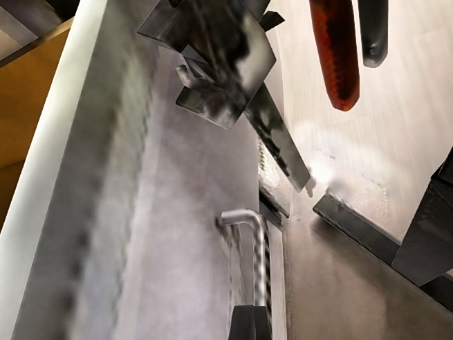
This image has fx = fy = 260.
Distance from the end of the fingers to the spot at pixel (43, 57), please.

25.5 cm.

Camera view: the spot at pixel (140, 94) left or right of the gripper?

Left.

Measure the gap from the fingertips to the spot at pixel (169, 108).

10.6 cm.

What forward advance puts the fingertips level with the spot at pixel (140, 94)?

2.3 cm.

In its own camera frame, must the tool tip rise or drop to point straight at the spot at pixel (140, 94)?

Up.

